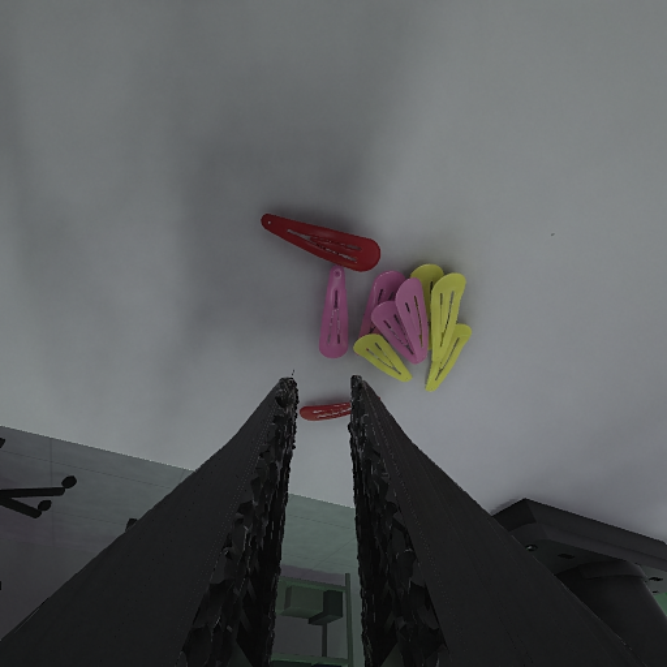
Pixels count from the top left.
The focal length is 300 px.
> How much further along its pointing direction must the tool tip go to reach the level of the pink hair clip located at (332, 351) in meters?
0.038m
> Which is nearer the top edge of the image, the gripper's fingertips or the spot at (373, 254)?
the spot at (373, 254)
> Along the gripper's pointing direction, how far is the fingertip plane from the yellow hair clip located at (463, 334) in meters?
0.037m
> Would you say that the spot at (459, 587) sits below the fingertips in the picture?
yes
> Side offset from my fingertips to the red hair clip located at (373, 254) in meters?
right: 0.019m
